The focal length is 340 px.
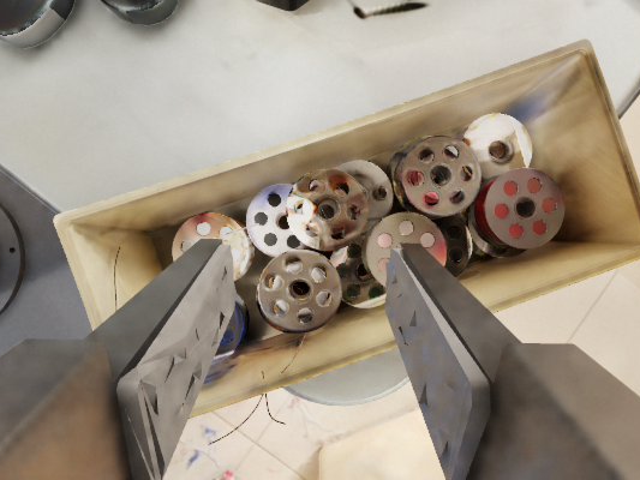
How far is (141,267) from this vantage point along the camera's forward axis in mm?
115

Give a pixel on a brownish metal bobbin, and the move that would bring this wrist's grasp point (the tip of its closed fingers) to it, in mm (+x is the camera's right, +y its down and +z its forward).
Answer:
(327, 196), offset (4, -22, 33)

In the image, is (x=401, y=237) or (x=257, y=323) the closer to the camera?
(x=401, y=237)

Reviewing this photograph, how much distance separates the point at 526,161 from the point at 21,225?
71.1 cm

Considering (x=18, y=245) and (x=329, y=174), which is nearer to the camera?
(x=329, y=174)

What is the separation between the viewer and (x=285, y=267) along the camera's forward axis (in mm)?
105

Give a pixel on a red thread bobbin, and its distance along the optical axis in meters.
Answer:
[501,216], 0.107 meters

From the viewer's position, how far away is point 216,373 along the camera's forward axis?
107 millimetres

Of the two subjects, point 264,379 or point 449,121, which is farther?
point 449,121

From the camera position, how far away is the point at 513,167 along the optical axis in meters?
0.118

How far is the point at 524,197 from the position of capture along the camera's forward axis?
0.349 feet

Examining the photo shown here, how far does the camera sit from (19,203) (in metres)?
0.557

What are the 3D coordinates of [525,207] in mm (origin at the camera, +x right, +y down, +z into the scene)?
(69, -11, 111)

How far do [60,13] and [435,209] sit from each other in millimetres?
152

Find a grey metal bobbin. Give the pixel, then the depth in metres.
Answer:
(425, 190), 0.106 metres

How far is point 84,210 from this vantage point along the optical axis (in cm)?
8.8

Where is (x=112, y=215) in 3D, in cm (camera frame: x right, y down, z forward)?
(-5.7, -0.7, 9.4)

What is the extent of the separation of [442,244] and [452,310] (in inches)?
2.52

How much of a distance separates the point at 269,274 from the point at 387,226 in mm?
40

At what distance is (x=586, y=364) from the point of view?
0.095 ft
